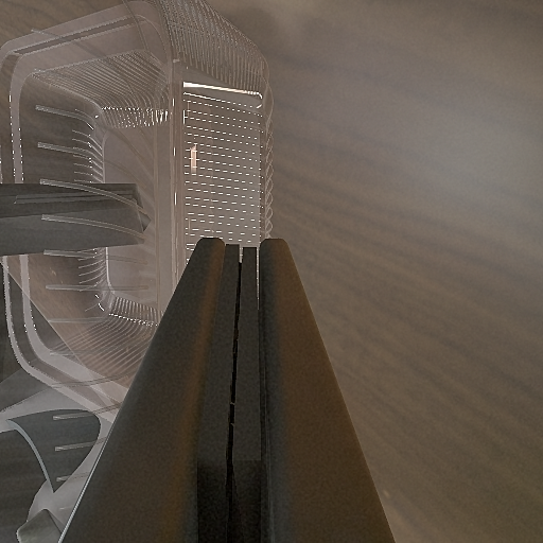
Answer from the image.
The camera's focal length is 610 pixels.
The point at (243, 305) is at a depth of 0.07 meters.
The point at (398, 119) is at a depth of 0.18 meters.
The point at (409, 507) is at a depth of 0.19 meters.
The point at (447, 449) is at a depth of 0.18 meters.
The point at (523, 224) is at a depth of 0.16 meters.
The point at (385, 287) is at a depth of 0.19 meters.
